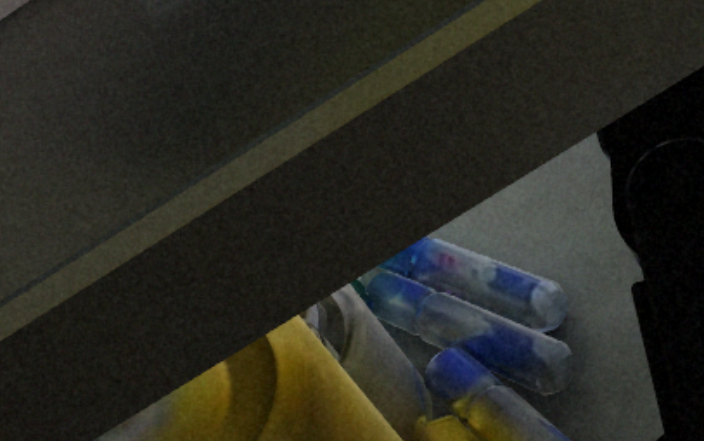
the depth at the blue capped glue bottle at (519, 438)? Round it.
~26 inches
What distance is the spot at (431, 310) from the camera at? Round it.
~29 inches
From where the camera sits, does the spot at (651, 80) lie nearer than the spot at (670, 215)? (yes/no)
Yes
dist the spot at (628, 142) to the blue capped glue bottle at (519, 438)? Round it.
~9 inches
Distance to the spot at (313, 389) exceeds distance to the spot at (256, 265) by how much? Round it.
~6 inches
Would you say the spot at (493, 310) is behind the spot at (628, 142), depth-wise, from the camera's view? (yes/no)
Yes
